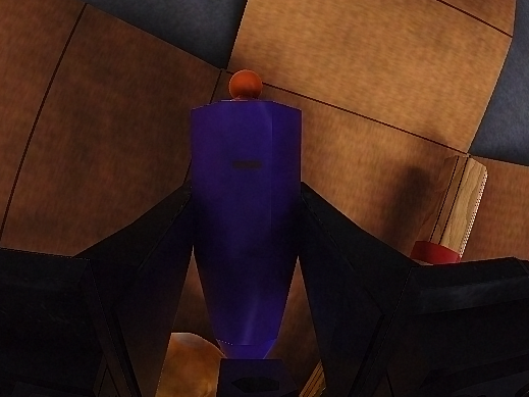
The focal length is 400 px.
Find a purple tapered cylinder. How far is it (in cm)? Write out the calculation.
Pixel: (233, 146)
Opposite edges: (192, 214), (299, 214)
Size in the image = 299 - 192 = 107 px
Actual size ~ 3.1 cm
Depth = focal length * actual size / size in the image = 400 * 3.1 / 107 = 11.6 cm
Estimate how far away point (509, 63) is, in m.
0.19
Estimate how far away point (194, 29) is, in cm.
17.7
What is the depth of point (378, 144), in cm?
17.2
